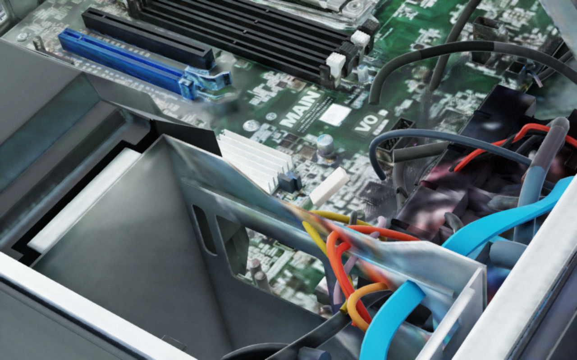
| nearest to cam (point x=182, y=80|point x=504, y=143) | point x=504, y=143 |
| point x=342, y=102 depth (from camera) | 532mm |
| viewer distance to point x=80, y=234 | 317mm |
| point x=125, y=80–point x=261, y=26 distance | 79mm |
| real distance point x=451, y=20 to point x=80, y=234 | 305mm |
| point x=261, y=26 depth (from camera) | 575mm |
| viewer distance to point x=125, y=80 | 569mm |
